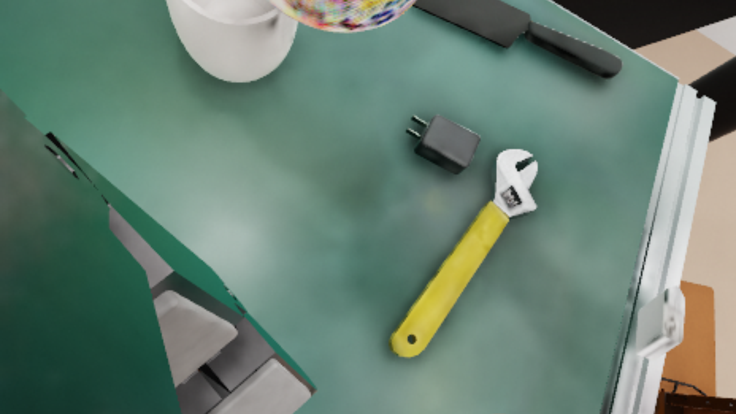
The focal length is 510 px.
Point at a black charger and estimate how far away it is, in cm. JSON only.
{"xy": [456, 148], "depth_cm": 39.2}
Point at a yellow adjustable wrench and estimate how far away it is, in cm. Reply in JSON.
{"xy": [448, 278], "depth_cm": 38.1}
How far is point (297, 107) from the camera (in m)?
0.38
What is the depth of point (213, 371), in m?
0.12
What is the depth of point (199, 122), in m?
0.36
